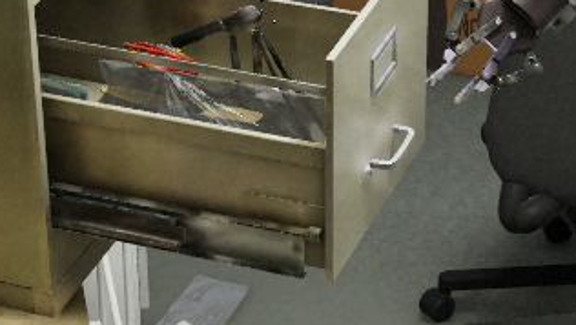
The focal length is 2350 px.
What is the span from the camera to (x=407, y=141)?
9.411 feet

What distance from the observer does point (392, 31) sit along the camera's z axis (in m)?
2.82

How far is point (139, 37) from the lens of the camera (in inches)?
122.79

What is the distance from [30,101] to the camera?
278.8 cm

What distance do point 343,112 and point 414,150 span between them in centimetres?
34.0

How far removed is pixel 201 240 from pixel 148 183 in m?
0.09

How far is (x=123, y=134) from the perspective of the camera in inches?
110.32

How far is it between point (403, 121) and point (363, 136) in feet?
0.54

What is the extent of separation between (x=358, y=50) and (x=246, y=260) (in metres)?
0.30

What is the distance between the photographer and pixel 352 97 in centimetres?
271.8

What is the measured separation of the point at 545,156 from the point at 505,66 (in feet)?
0.55

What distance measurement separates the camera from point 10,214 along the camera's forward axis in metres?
2.89

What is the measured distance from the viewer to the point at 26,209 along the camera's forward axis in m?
2.87

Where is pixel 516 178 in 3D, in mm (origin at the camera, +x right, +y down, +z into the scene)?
(392, 27, 4026)

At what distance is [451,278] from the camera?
4465mm

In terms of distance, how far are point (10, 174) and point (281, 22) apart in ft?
1.37

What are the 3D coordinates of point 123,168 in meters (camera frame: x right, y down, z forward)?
(-0.199, 0.008, 2.828)

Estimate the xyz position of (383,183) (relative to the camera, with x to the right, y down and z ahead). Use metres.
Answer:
(0.118, 0.026, 2.909)
